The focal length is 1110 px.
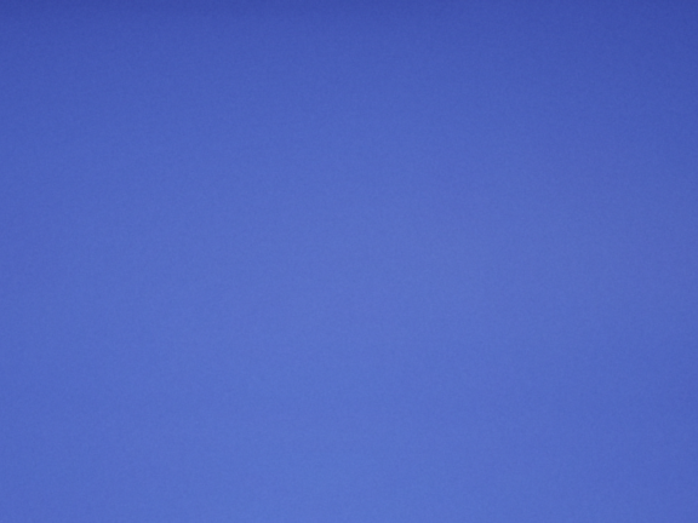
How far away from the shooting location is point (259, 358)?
0.031 meters

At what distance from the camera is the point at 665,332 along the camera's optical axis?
3.1 centimetres

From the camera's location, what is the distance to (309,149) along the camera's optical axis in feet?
0.097

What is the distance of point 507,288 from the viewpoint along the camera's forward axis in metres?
0.030

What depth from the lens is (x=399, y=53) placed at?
30mm

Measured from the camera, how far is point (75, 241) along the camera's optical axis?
30mm

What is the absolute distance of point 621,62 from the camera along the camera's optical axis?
3.0 centimetres

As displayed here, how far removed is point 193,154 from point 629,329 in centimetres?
1.3

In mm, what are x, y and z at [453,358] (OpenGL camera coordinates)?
(3, -3, -32)

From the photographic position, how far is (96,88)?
0.096 feet

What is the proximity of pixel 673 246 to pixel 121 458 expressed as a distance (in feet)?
0.058

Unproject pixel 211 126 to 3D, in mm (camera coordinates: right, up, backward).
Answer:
(-4, 4, -29)

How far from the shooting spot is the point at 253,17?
0.097 feet

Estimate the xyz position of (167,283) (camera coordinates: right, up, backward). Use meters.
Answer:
(-0.005, -0.001, -0.030)
